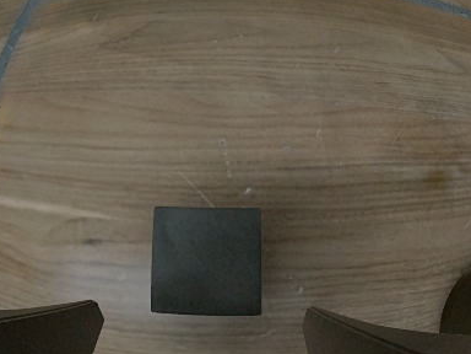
vertical offset of the spot at pixel (464,110) from the tool axis in the gripper frame in cm?
=> 4.0 centimeters up
How far away does the grey cube near (202,263) sit from the point where this was shot in cm?
=> 13.0 centimeters
From the jaws, how far left or right is the spot at pixel (464,110) in cm?
=> 23.4 centimeters to the right
Find: distance between gripper tips and the spot at pixel (361,282). In cm, please.
=> 13.2 centimeters
Report the depth value at the spot at pixel (464,110). In cm, please.
=> 21.9 centimeters
whats the distance gripper tips -> the spot at pixel (269,306)
In cm, please.
=> 9.5 centimeters
